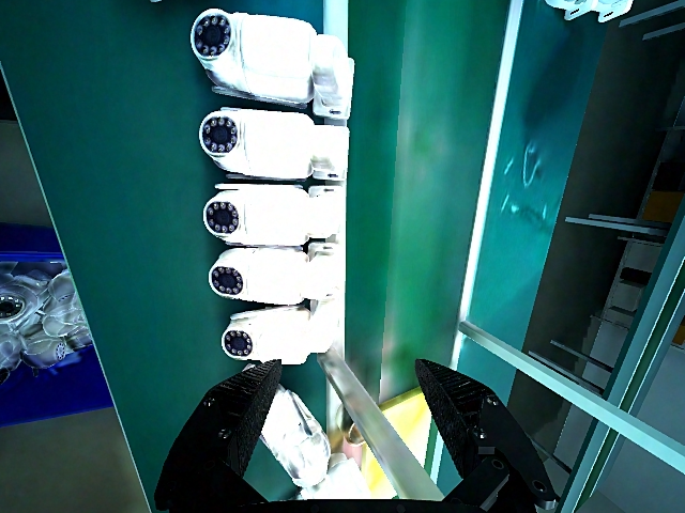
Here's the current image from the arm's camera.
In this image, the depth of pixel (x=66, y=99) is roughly 12.1in.
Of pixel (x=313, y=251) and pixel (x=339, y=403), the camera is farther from pixel (x=339, y=403).
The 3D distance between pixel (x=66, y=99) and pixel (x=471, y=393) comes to 19.4in.
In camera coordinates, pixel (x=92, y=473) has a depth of 44.2in.
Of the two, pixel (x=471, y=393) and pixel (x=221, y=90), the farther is pixel (x=221, y=90).
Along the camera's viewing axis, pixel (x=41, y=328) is 30.2in out.
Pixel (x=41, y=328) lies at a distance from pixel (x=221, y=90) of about 37.2in.
